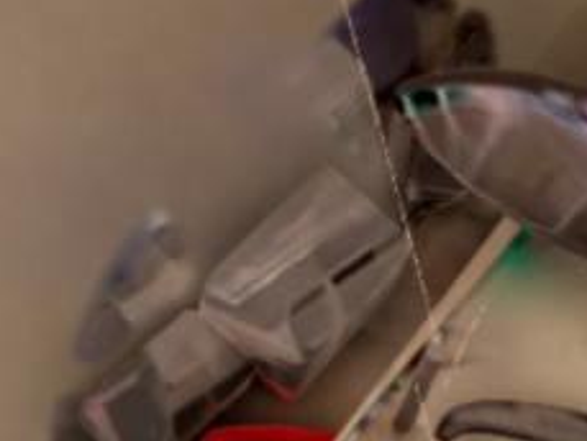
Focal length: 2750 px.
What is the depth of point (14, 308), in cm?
94.7
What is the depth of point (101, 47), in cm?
100.3
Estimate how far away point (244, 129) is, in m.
0.993
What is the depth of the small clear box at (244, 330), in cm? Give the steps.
Physical size ≈ 4.7 cm
Edge pixels: (205, 291), (303, 389)
Size in pixels = √((303 − 205)² + (389 − 291)²) = 139 px
Distance = focal length × physical size / size in pixels = 2750 × 4.7 / 139 = 93.0 cm
